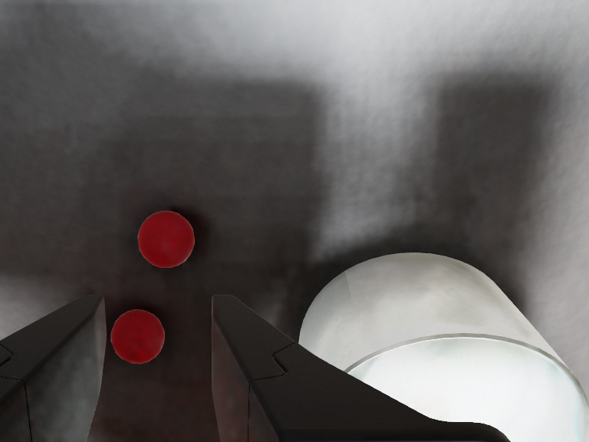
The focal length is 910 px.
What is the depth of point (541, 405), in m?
0.205
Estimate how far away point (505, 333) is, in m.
0.182
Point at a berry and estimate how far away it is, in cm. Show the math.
Position in the image: (132, 331)
Edges: (127, 361), (148, 311)
Apparent size = sqrt((148 - 127)^2 + (361 - 311)^2) = 54 px
Physical size: about 1.3 cm
Distance = focal length * physical size / apparent size = 910 * 1.3 / 54 = 21.9 cm
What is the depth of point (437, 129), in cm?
20.1
